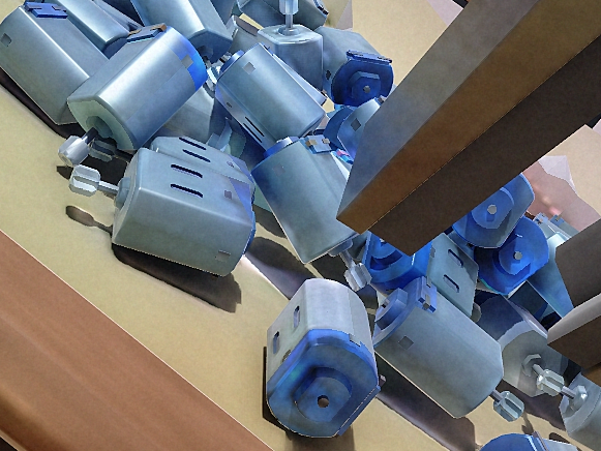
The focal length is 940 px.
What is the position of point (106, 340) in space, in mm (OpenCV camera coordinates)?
(-24, 14, 118)

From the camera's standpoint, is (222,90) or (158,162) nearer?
(158,162)

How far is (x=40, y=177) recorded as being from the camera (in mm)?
184

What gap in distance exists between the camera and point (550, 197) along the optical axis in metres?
0.448

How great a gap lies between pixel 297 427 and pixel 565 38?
9.0 cm

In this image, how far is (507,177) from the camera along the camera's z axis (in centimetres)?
11.4

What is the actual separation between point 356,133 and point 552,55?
0.425ft

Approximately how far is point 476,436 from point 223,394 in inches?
2.92

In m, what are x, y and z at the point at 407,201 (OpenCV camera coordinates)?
(0.014, -0.003, 0.122)

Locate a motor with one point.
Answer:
(146, 65)

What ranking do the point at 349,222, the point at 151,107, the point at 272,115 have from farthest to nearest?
the point at 272,115 → the point at 151,107 → the point at 349,222

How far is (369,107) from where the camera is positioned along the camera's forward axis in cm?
22.8

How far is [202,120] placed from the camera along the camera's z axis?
9.02 inches

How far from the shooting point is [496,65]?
102mm

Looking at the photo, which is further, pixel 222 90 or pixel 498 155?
pixel 222 90

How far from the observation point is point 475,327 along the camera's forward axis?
20.0cm

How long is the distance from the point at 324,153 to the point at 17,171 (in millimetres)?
66

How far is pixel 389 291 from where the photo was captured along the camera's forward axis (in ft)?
0.675
